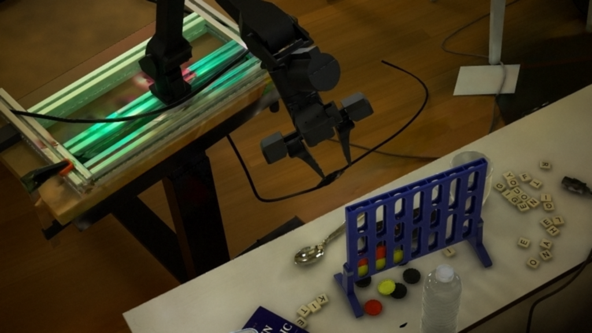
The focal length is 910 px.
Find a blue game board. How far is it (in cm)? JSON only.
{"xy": [440, 229], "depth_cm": 162.5}
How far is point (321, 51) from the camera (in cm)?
308.4
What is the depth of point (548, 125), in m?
1.932
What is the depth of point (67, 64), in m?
1.998
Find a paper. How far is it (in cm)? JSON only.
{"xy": [481, 84], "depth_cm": 291.8}
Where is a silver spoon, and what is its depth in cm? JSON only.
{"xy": [302, 259], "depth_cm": 172.3}
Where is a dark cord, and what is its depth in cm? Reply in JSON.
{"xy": [556, 291], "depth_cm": 166.3}
